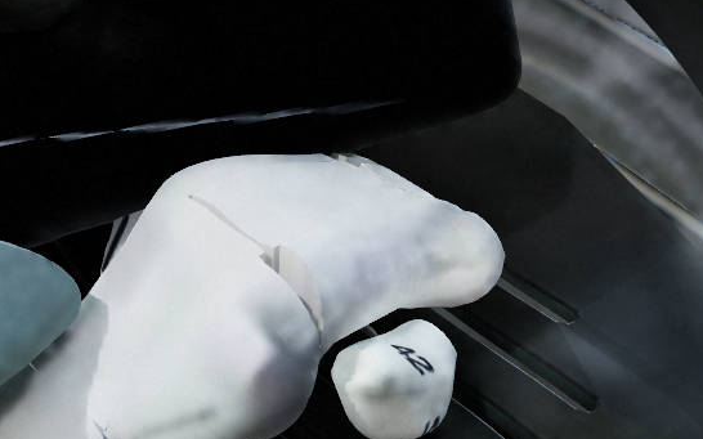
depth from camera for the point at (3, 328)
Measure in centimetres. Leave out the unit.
21

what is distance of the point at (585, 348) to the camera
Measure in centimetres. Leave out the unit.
32

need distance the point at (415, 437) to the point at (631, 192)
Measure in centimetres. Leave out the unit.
15

